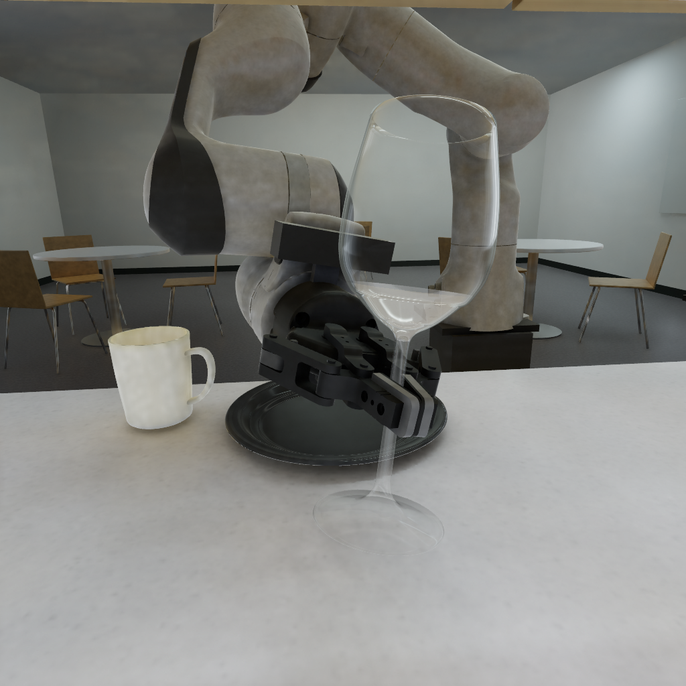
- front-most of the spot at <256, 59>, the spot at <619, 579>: spot at <619, 579>
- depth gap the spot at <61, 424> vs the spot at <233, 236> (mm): 88
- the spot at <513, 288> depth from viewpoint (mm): 816
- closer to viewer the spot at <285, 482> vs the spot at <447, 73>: spot at <285, 482>
